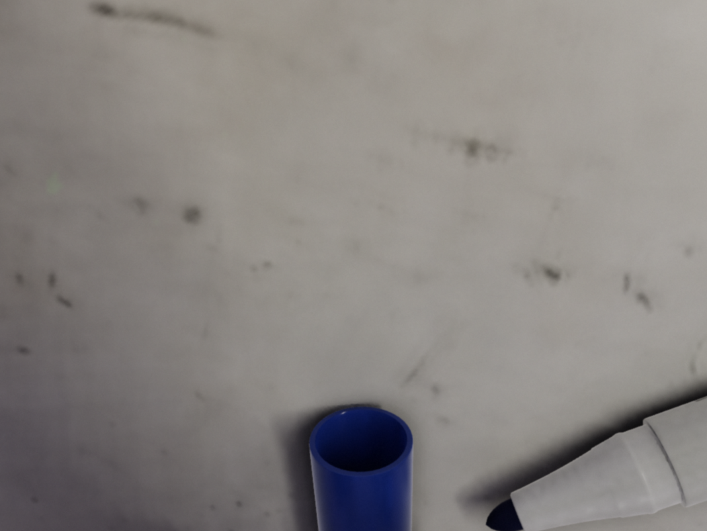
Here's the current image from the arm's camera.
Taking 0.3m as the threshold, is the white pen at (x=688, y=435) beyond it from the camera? No
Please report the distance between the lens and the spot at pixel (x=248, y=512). 0.116m
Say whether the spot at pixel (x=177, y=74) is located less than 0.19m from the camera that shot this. Yes
